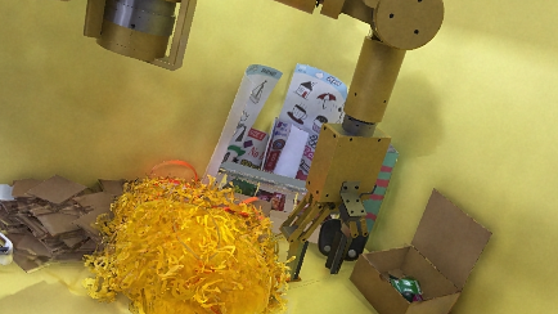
**Question:** The shredded paper mound at <179, 292> from the white curled sticker sheet at <255, 94>, distance? In centimeters, please. Return JSON.
**Answer:** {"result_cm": 37.4}

**Question:** Please tell me the depth of the spot at <226, 124> as seen from the camera. In centimeters, please. Return JSON.
**Answer:** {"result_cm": 69.7}

**Question:** depth of the white curled sticker sheet at <255, 94>
In centimeters, please. Return JSON.
**Answer:** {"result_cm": 76.6}

**Question:** Find the depth of the spot at <265, 92>. In centimeters, please. Return JSON.
**Answer:** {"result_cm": 77.2}

